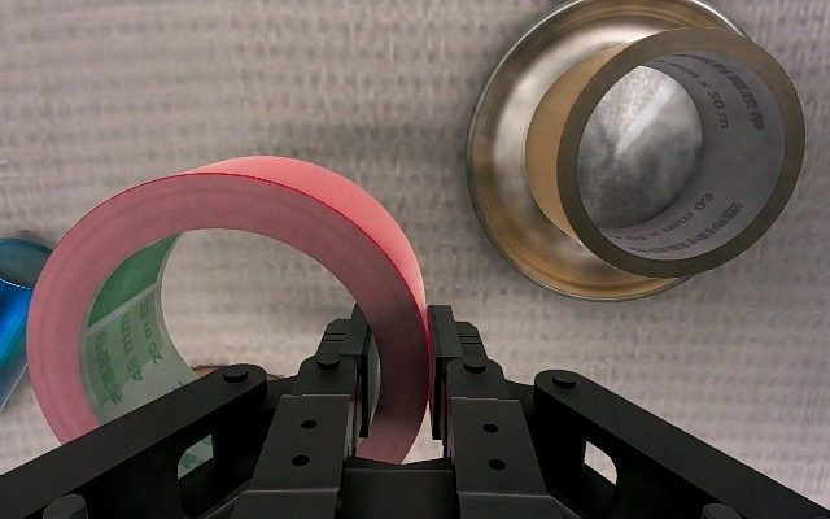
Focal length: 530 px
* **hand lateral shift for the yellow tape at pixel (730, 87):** 12.9cm right
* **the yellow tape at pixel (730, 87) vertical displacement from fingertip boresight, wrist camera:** 7.4cm up
